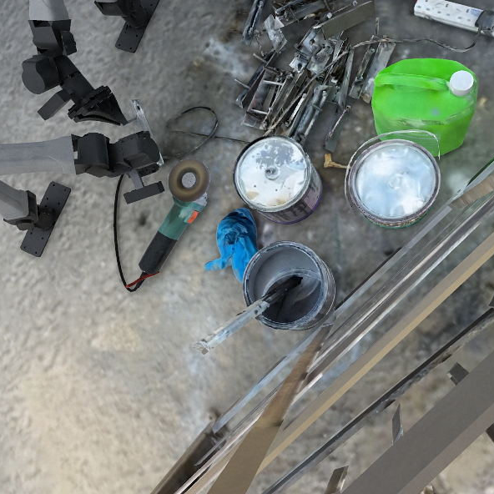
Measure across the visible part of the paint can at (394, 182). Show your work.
Actual span ≈ 17.6 cm
Edges: (363, 214), (427, 150)
Span in pixels = √((427 - 363)² + (214 - 150)²) = 91 px
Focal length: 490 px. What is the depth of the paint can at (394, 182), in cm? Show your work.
Distance from the camera = focal length × actual span / span in pixels = 490 × 17.6 / 91 = 94.8 cm
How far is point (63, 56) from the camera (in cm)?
110.9
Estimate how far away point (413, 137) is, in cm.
99.2
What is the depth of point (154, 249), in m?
1.16
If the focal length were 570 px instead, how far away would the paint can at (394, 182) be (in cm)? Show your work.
Distance from the camera = focal length × actual span / span in pixels = 570 × 17.6 / 91 = 110.2 cm
